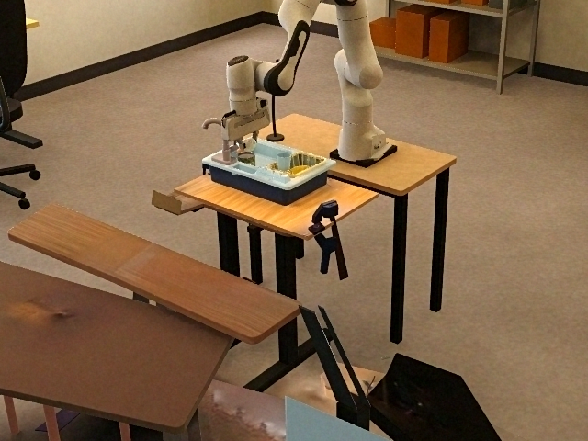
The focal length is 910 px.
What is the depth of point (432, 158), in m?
3.412
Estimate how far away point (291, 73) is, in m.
2.917
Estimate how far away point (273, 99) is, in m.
3.545
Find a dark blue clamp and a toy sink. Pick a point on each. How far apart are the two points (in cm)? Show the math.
Dark blue clamp: pixel (329, 212), depth ≈ 285.1 cm
Toy sink: pixel (251, 177), depth ≈ 304.9 cm
Gap across the image ≈ 28.0 cm
Depth gap = 304.9 − 285.1 = 19.8 cm
Distance = √(gap across the image² + depth gap²) = √(28.0² + 19.8²) = 34.3 cm
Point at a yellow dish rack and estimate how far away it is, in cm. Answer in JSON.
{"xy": [292, 176], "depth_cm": 301.5}
